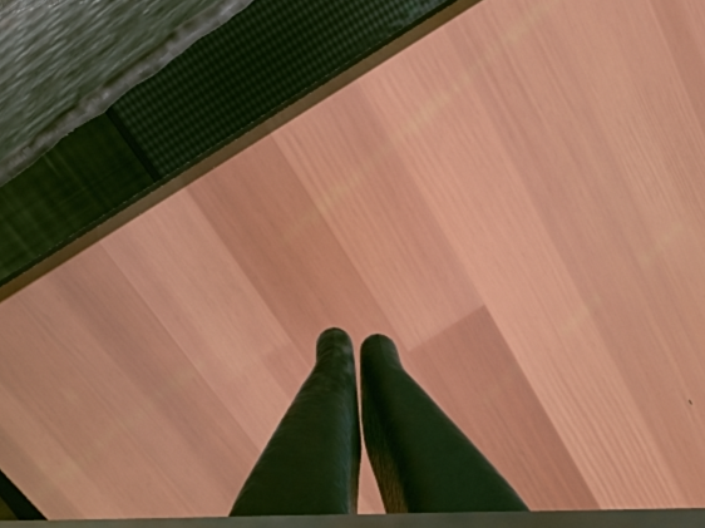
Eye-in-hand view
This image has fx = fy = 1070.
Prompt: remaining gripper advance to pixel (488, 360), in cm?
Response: 30.8 cm

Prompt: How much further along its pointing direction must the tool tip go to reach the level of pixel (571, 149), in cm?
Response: 30.8 cm

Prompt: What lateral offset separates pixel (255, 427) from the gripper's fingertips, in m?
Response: 0.040 m left

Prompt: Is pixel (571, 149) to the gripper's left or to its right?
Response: Right

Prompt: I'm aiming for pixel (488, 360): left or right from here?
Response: Right

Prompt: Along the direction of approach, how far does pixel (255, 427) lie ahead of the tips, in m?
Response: 0.282 m

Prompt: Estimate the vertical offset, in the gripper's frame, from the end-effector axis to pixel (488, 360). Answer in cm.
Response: 15.2 cm down

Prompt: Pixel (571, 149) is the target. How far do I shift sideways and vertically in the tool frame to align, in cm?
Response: 11.0 cm right, then 4.2 cm down

